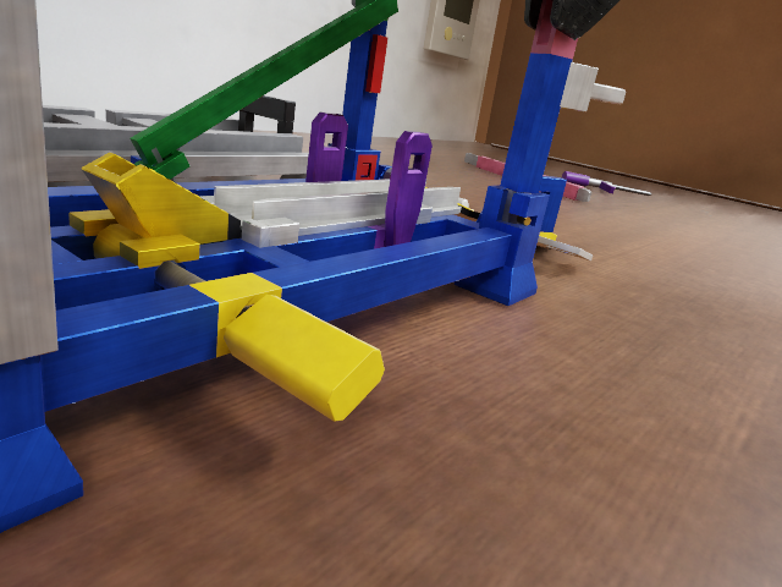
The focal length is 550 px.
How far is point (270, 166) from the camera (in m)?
0.341
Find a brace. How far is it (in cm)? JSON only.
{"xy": [172, 140], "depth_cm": 19.6}
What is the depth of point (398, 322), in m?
0.201
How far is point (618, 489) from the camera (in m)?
0.130
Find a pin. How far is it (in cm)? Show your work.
Position in the image: (331, 355)
Endpoints: (281, 387), (324, 321)
Apparent span = √((324 - 281)² + (387 - 321)²) = 79 px
True span ≈ 1.7 cm
Distance = focal length · true span / apparent span = 550 · 1.7 / 79 = 11.8 cm
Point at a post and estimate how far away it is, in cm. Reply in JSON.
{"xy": [533, 135], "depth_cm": 22.0}
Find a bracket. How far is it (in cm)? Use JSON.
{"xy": [409, 207], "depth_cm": 21.6}
